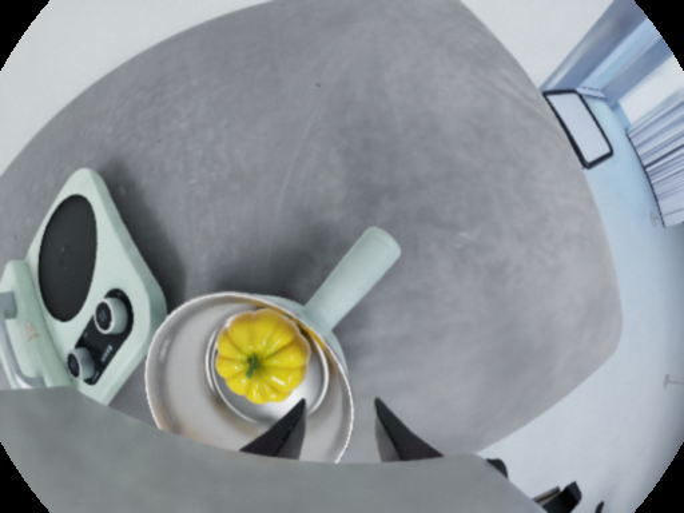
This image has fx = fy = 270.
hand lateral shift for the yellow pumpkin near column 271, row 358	52 mm to the left
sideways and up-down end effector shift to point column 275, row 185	68 mm to the left, then 137 mm up
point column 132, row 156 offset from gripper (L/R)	289 mm to the left
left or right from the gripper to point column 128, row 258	left
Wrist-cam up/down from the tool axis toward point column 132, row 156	up
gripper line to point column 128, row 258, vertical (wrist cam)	72 mm up
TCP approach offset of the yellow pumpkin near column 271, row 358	52 mm
